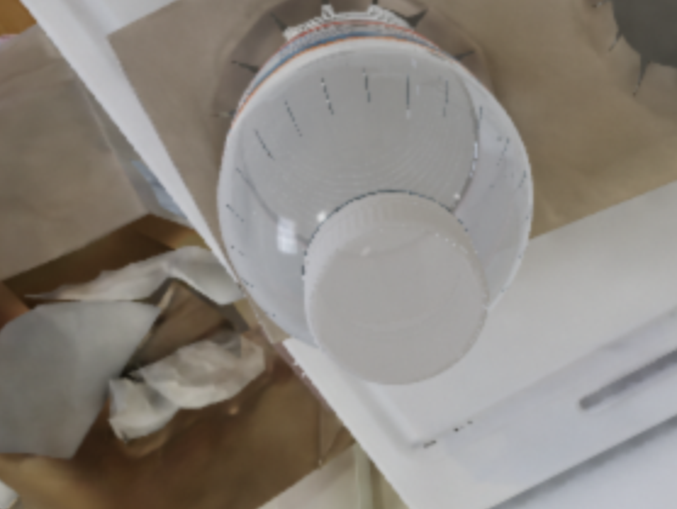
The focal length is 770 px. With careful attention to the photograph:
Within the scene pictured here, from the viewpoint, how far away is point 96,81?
297mm

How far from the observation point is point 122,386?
0.56 metres

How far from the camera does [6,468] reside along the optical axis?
558mm

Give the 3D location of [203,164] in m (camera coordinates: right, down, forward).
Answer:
(-0.041, -0.027, 0.231)

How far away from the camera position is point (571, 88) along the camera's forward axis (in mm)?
224

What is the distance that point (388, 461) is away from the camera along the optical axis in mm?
366

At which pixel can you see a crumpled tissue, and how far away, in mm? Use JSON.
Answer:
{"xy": [213, 371], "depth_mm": 576}

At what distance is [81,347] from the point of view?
529 mm

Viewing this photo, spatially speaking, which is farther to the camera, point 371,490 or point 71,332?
point 371,490

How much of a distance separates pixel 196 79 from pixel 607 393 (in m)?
0.25

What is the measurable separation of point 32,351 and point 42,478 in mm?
139

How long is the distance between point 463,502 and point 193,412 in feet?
1.19

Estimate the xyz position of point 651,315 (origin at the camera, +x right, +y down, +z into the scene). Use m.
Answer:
(0.137, 0.027, 0.341)

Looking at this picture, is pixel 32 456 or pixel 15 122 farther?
pixel 32 456

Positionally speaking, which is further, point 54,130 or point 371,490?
point 371,490

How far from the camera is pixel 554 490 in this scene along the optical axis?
15.04 inches

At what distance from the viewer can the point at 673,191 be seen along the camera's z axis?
0.32 metres

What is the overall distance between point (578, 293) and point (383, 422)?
106 millimetres

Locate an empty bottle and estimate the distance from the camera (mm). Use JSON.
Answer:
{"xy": [373, 93], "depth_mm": 134}

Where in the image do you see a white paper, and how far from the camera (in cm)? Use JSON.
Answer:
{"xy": [52, 359], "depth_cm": 52.6}
